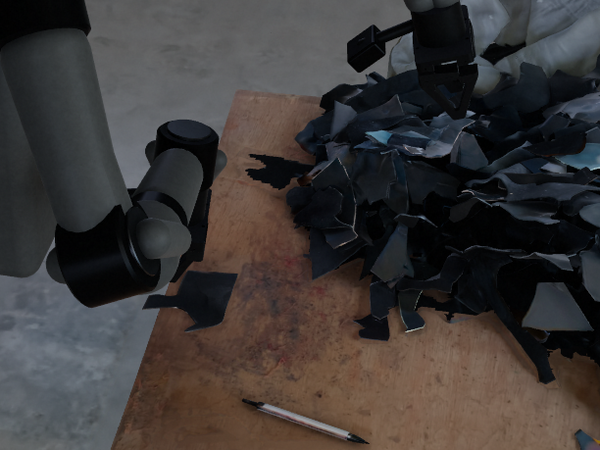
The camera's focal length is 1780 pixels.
Measure point (71, 206) to the dark pronged flat scrap at (197, 286), straight line.
Answer:
Approx. 0.57 m.
how much further is point (241, 135) than the white marker at (308, 422) from the cam
Answer:
Approx. 0.44 m.
Where along the depth axis is point (175, 262), counting from the camera?
Answer:
Approx. 1.62 m.
Range to the dark pronged flat scrap at (197, 286)?
Answer:
Approx. 2.08 m.
Is point (71, 206) or point (532, 431) the nearer one?
Answer:
Point (71, 206).
For the log: distance between the white marker at (308, 422) and point (260, 176)?
Answer:
Approx. 0.46 m.
Point (23, 198) or point (524, 81), which one's closer?
Answer:
Point (23, 198).
